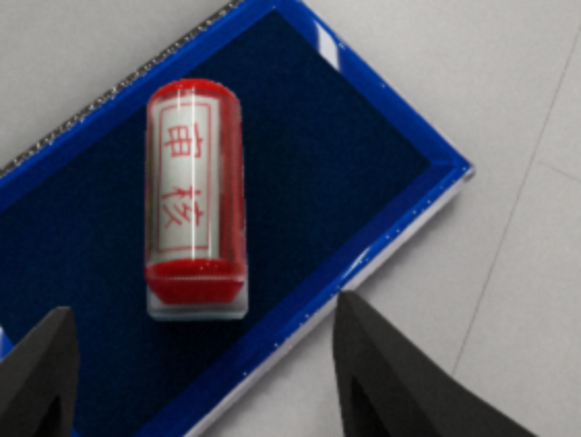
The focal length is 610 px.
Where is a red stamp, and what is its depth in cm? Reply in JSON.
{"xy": [195, 110], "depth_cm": 11.7}
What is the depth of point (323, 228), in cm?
16.6
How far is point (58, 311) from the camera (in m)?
0.106
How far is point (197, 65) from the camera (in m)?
0.182
